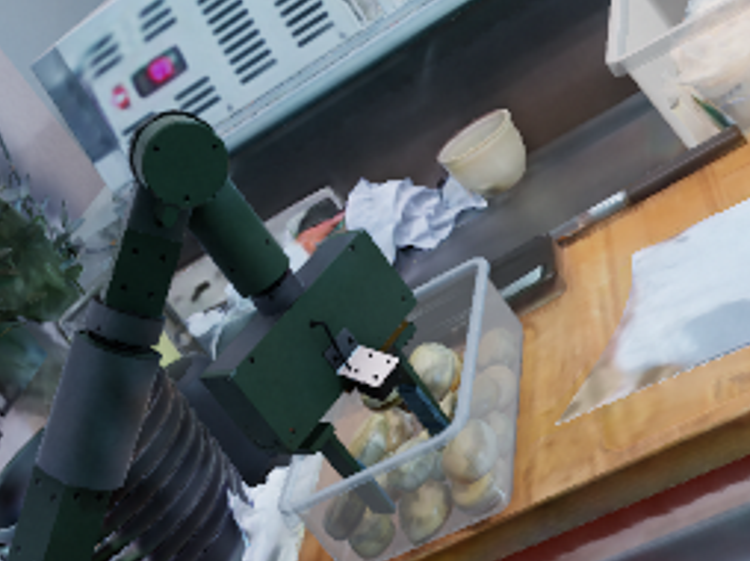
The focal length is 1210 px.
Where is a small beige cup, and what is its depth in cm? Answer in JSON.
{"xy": [500, 163], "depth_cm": 139.3}
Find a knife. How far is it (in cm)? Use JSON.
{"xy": [615, 205], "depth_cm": 107.7}
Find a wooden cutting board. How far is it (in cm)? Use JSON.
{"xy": [704, 420], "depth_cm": 75.6}
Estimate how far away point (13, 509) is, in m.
1.087
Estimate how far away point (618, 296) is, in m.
0.958
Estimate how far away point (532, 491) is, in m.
0.811
